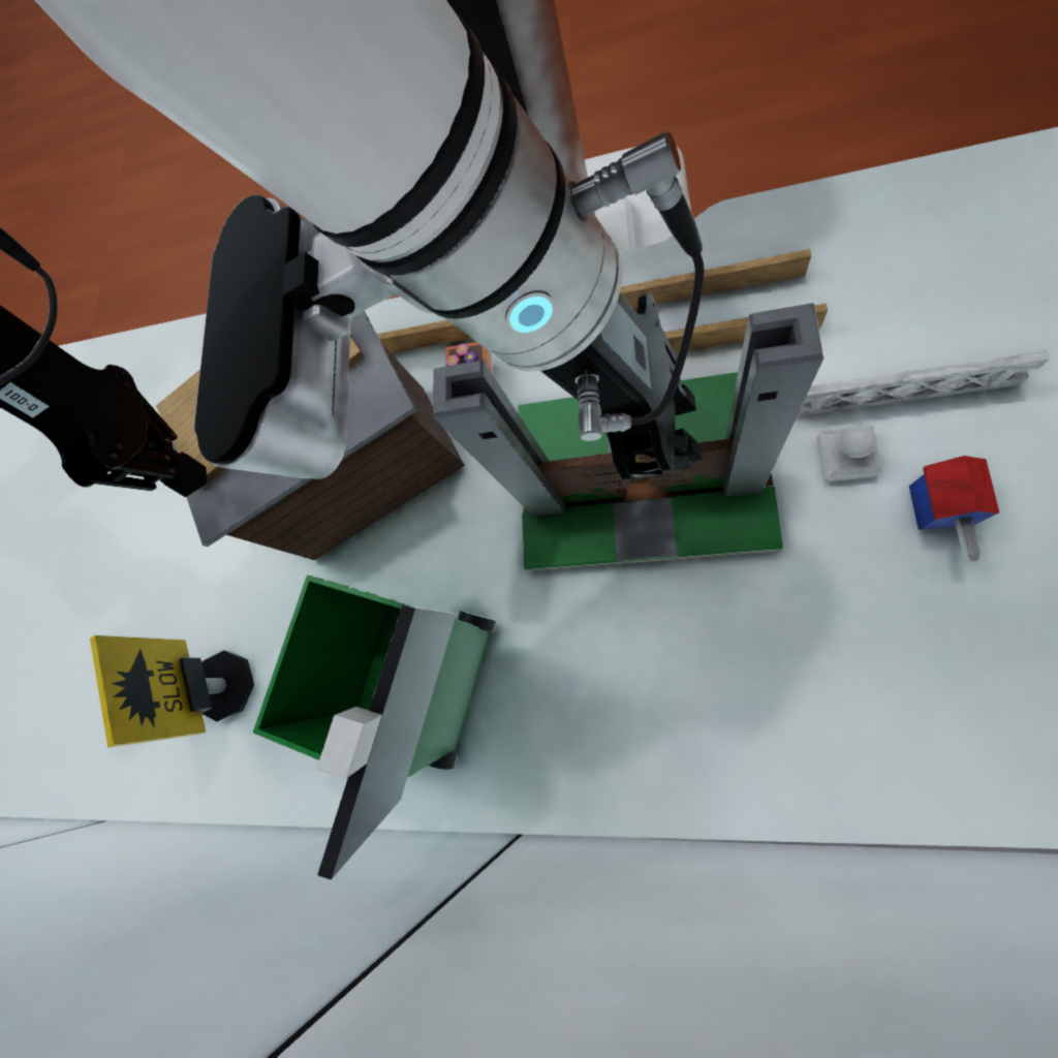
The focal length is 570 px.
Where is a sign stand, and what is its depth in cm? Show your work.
Position in the image: (217, 679)
Endpoints: (186, 692), (253, 678)
Apparent size = √((253 − 186)² + (692 − 678)²) = 68 px
Real size ≈ 5.4 cm
Distance from the camera = focal length × real size ÷ apparent size = 570 × 5.4 ÷ 68 = 45.3 cm
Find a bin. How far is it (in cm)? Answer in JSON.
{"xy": [390, 696], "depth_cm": 24.0}
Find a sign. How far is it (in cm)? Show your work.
Position in the image: (146, 663)
Endpoints: (139, 637), (156, 740)
Apparent size = √((156 − 139)² + (740 − 637)²) = 104 px
Real size ≈ 8.0 cm
Distance from the camera = focal length × real size ÷ apparent size = 570 × 8.0 ÷ 104 = 43.8 cm
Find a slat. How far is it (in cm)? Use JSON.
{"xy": [794, 263], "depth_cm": 44.1}
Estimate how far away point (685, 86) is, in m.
1.408
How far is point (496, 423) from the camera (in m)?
0.286
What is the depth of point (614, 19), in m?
1.511
